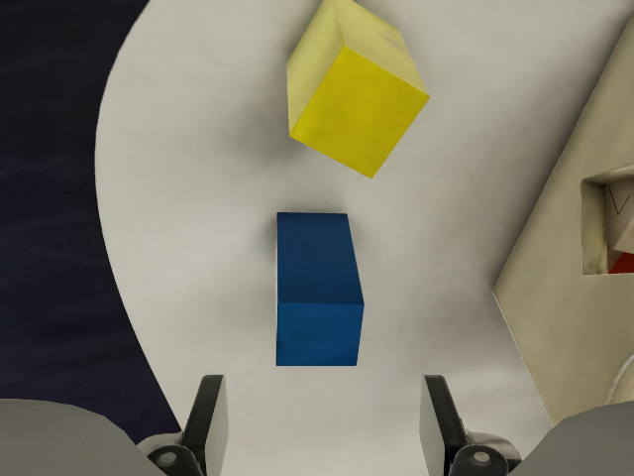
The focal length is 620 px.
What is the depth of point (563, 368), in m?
0.22
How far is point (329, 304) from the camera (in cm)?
20.8
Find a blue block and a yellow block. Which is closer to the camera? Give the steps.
Blue block: at (305, 276), depth ≈ 22.0 cm
Yellow block: at (342, 118), depth ≈ 16.9 cm
Compare the depths: 16.9 < 22.0
Closer to the camera: yellow block
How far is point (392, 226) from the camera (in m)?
0.26
